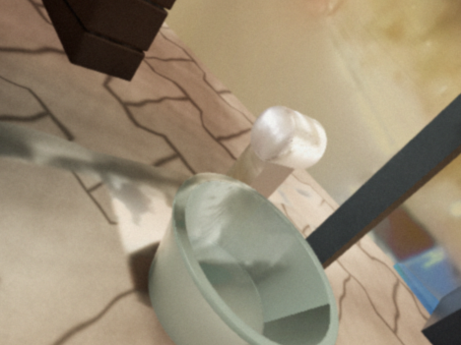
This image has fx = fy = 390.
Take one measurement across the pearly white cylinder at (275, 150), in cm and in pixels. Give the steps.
Real size ≈ 8.7 cm
Edge pixels: (250, 136), (306, 167)
Size in the image = √((306 − 250)² + (167 − 136)²) = 64 px
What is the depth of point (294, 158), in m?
0.487
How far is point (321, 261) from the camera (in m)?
0.543
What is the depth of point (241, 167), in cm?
55.0
